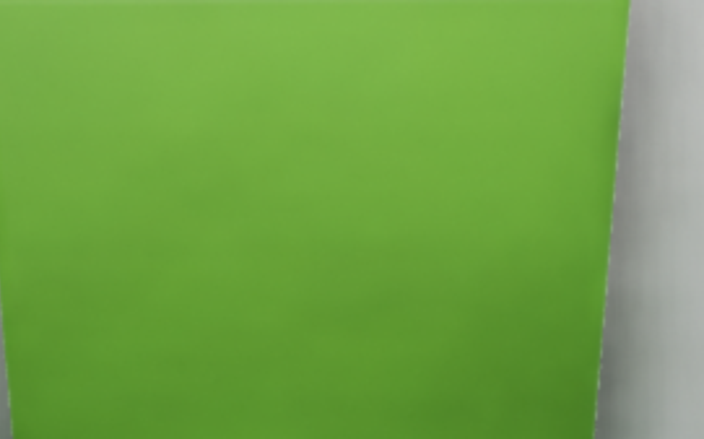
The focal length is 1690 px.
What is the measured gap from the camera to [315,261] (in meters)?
0.08

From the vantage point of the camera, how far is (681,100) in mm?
95

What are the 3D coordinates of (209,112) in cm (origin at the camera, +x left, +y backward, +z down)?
(0.7, -8.1, -0.5)

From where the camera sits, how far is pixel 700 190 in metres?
0.10

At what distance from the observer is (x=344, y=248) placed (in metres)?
0.08

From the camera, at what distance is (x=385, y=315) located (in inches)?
3.36

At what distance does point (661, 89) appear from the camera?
0.309 ft

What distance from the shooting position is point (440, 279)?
0.09 metres

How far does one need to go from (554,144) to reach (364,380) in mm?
16

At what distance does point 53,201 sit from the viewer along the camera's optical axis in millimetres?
82

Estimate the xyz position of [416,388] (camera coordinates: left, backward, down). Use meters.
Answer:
(-0.003, -0.087, 0.009)
